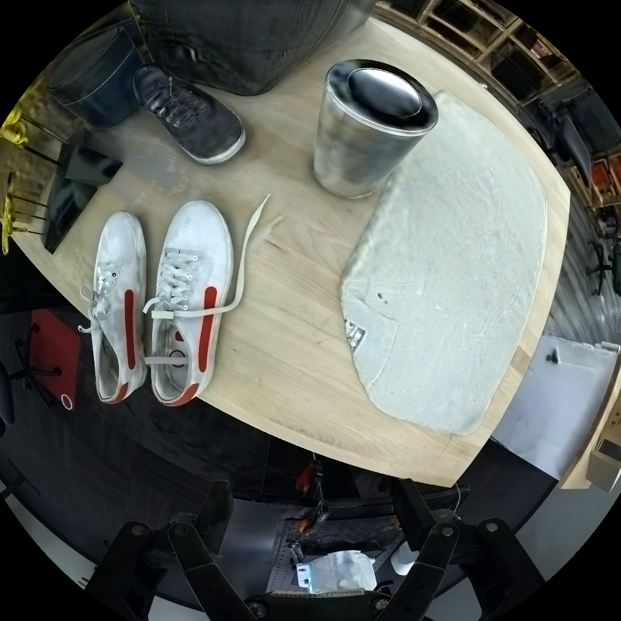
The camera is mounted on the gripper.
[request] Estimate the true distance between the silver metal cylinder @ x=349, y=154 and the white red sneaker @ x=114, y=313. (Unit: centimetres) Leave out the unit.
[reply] 29.2
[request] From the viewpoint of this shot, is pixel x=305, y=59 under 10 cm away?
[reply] No
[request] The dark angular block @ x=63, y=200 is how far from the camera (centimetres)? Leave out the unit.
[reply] 21.0
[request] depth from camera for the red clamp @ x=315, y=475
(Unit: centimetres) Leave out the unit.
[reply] 41.2
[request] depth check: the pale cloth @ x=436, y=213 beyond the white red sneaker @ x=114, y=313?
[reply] Yes
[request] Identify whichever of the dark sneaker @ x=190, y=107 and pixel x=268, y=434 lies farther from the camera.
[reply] pixel x=268, y=434
